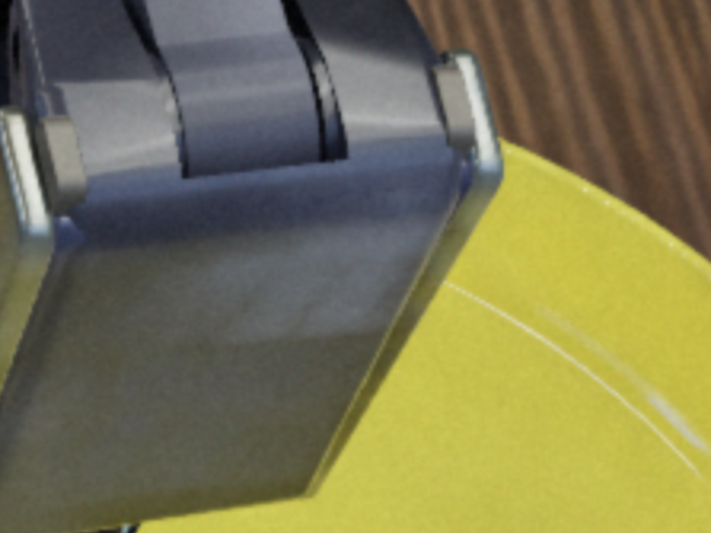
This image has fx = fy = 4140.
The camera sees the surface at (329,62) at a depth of 27.1 cm.
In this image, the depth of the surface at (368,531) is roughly 45.1 cm.
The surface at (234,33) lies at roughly 27.1 cm from the camera.
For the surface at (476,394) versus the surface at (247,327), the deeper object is the surface at (476,394).
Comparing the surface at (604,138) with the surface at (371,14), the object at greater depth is the surface at (604,138).
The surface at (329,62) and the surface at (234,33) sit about 0.7 cm from each other.
